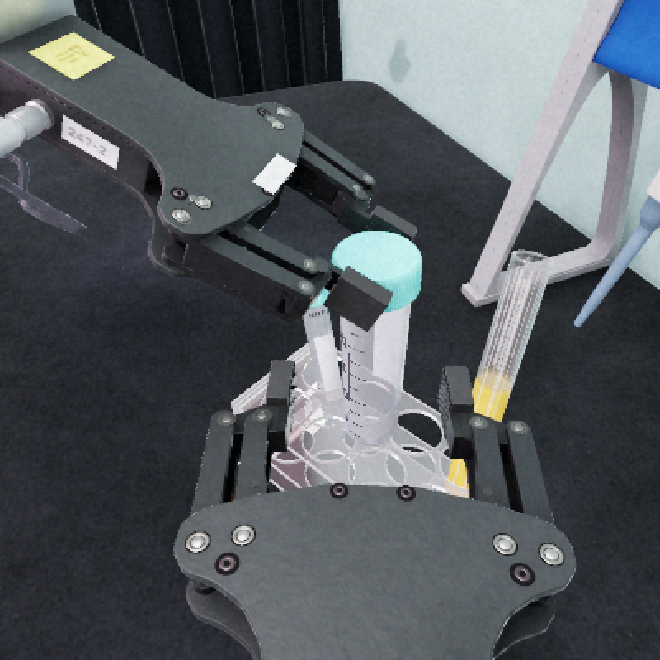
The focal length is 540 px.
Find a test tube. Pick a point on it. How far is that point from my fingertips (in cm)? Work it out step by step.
Where the fingertips would meet: pixel (368, 368), depth: about 18.5 cm
Test tube: pixel (510, 335), depth: about 25.3 cm
Forward = object depth - fingertip depth = 25.3 - 18.5 = 6.8 cm
Right of the fingertips: about 6.9 cm
Down from the fingertips: about -1.0 cm
Total distance = sqrt(forward^2 + right^2 + down^2) = sqrt(6.8^2 + 6.9^2 + (-1.0)^2) = 9.7 cm
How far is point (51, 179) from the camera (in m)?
0.67
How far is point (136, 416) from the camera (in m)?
0.41
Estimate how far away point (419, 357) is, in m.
0.45
